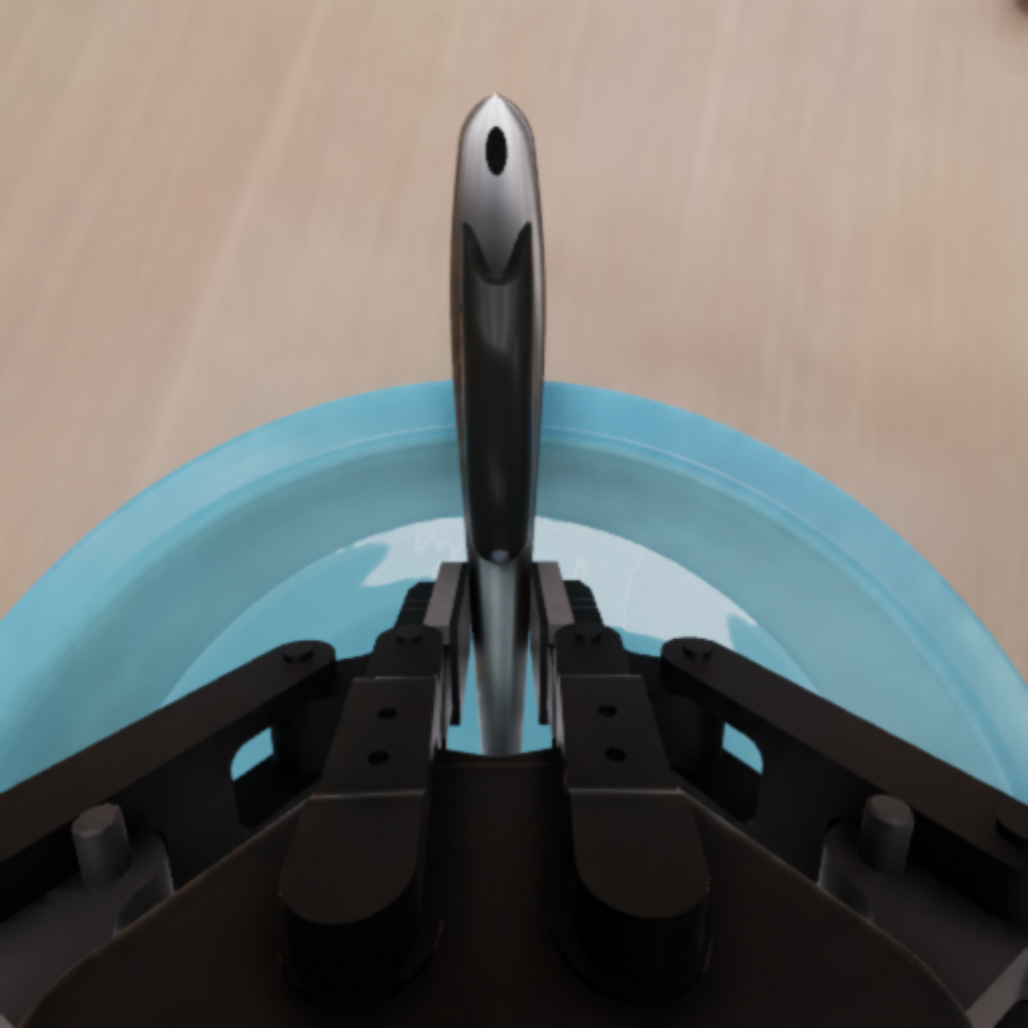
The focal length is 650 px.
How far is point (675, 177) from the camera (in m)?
0.283
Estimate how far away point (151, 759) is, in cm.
8.4
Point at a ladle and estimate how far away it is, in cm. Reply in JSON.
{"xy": [480, 366], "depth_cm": 13.0}
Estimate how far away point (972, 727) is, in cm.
14.6
